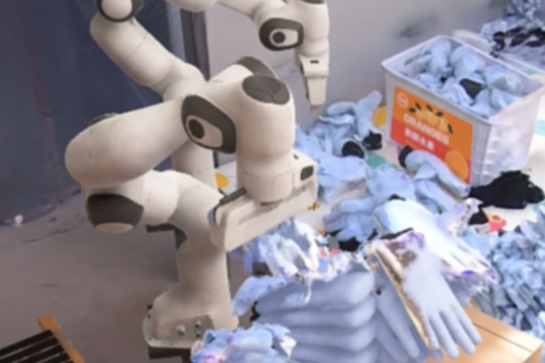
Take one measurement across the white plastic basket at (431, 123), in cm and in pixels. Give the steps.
True span: about 53.0 cm
Edges: (386, 72), (529, 146)
Apparent span = sqrt((529 - 386)^2 + (146 - 72)^2) = 161 px
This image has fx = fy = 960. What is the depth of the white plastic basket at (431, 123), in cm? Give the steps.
Depth = focal length * true span / apparent span = 960 * 53.0 / 161 = 316.0 cm
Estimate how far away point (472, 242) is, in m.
2.788
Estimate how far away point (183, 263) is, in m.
2.111
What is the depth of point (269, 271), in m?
1.492
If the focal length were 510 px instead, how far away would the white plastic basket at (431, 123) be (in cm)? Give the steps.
Depth = focal length * true span / apparent span = 510 * 53.0 / 161 = 167.9 cm
